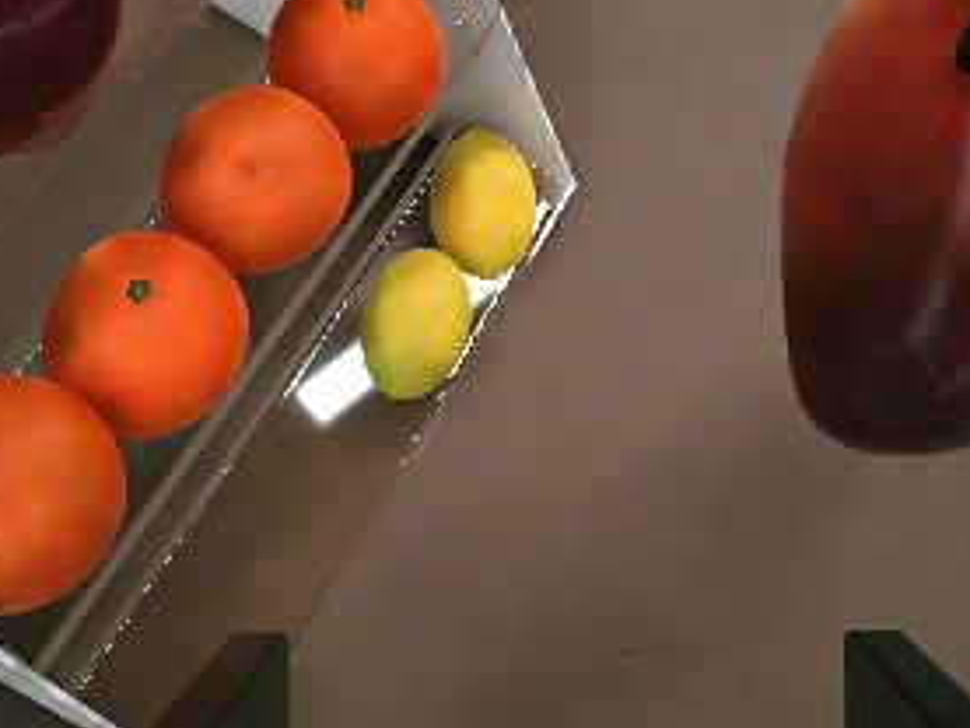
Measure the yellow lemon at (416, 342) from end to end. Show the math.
Physical span ≈ 7.3 cm
Edge pixels: (416, 249), (416, 395)
Span in the image = 395 − 249 = 146 px
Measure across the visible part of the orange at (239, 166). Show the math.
Physical span ≈ 7.0 cm
Edge pixels: (180, 126), (332, 230)
Span in the image = √((332 − 180)² + (230 − 126)²) = 184 px
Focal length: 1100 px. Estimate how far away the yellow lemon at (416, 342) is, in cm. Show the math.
Depth = focal length × physical span / span in the image = 1100 × 7.3 / 146 = 55.0 cm
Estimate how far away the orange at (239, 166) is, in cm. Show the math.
Depth = focal length × physical span / span in the image = 1100 × 7.0 / 184 = 41.8 cm
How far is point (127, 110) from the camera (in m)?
0.594
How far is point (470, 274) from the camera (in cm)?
58.2
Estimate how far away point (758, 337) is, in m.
0.651
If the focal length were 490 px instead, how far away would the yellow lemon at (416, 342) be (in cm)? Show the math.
Depth = focal length × physical span / span in the image = 490 × 7.3 / 146 = 24.5 cm
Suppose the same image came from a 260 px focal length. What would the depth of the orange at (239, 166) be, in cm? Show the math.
Depth = focal length × physical span / span in the image = 260 × 7.0 / 184 = 9.9 cm
